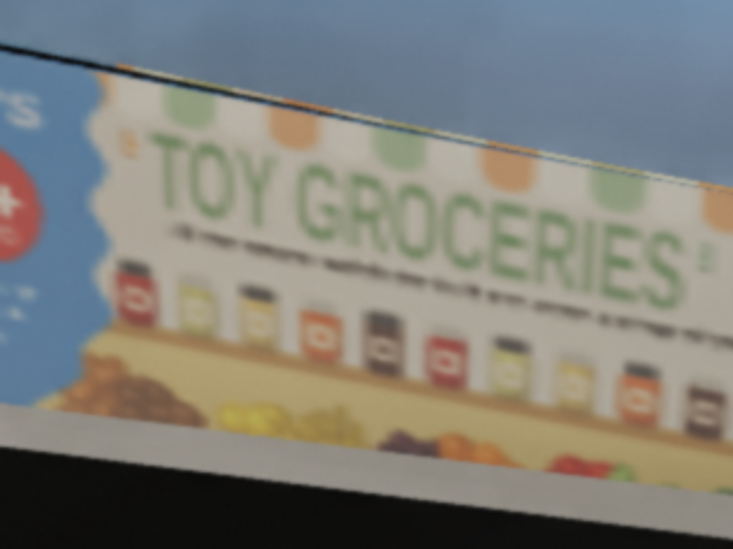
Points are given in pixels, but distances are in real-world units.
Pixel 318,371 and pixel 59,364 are 0.077 m apart.
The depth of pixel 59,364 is 0.819 m.
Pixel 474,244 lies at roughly 0.755 m from the camera.
